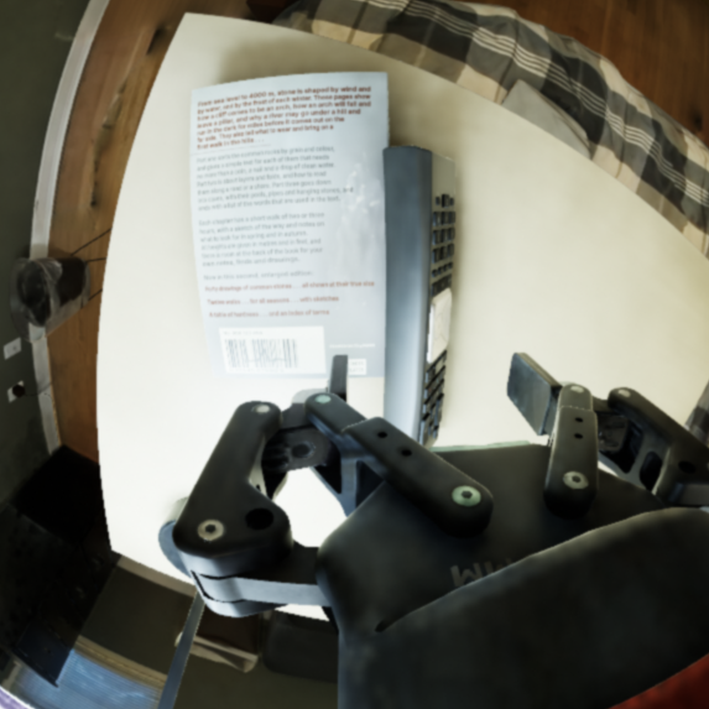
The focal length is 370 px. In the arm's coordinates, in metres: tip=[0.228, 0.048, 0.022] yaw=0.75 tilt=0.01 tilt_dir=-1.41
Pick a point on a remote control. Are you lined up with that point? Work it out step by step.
Remote control: at (426, 324)
Where the gripper would land: (420, 345)
Error right in the picture ≈ 0.002 m
Error up in the picture ≈ 0.011 m
Picture right, in the arm's axes = (cos(yaw), sin(yaw)) = (cos(0.75), sin(0.75)) = (0.732, 0.682)
Picture up, in the arm's axes = (-sin(yaw), cos(yaw)) = (-0.682, 0.732)
Move = error right · picture right + error up · picture up = 0.002 · (0.732, 0.682) + 0.011 · (-0.682, 0.732) = (-0.006, 0.009) m
Goal = tip + move = (0.228, 0.048) + (-0.006, 0.009) = (0.222, 0.057) m
Distance to move = √((-0.006)² + 0.009²) = 0.011 m
Lined up (within 0.02 m)? 0.011 < 0.02, so yes
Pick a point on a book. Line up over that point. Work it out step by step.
Book: at (265, 230)
Where the gripper would land: (420, 345)
Error right in the picture ≈ -0.081 m
Error up in the picture ≈ 0.058 m
Picture right, in the arm's axes = (cos(yaw), sin(yaw)) = (cos(0.75), sin(0.75)) = (0.732, 0.682)
Picture up, in the arm's axes = (-sin(yaw), cos(yaw)) = (-0.682, 0.732)
Move = error right · picture right + error up · picture up = -0.081 · (0.732, 0.682) + 0.058 · (-0.682, 0.732) = (-0.099, -0.013) m
Goal = tip + move = (0.228, 0.048) + (-0.099, -0.013) = (0.129, 0.035) m
Distance to move = √((-0.099)² + (-0.013)²) = 0.100 m
Lined up before the move (within 0.02 m)? 0.100 ≥ 0.02, so no
